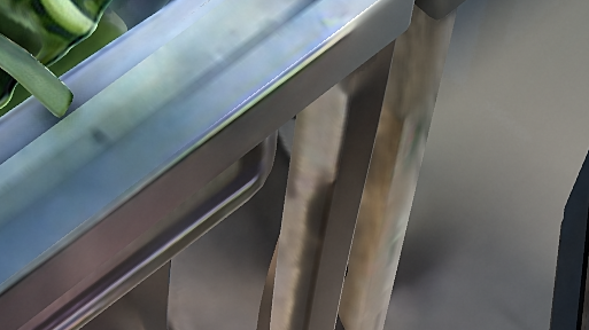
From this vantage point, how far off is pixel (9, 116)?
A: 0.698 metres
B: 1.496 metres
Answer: A: 0.698 metres
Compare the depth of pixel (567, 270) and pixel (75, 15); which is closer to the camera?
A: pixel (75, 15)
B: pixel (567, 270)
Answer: A: pixel (75, 15)
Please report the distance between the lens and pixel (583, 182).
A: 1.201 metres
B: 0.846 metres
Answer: A: 1.201 metres
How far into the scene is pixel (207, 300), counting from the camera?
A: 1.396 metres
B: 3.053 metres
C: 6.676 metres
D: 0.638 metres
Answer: A: 1.396 metres
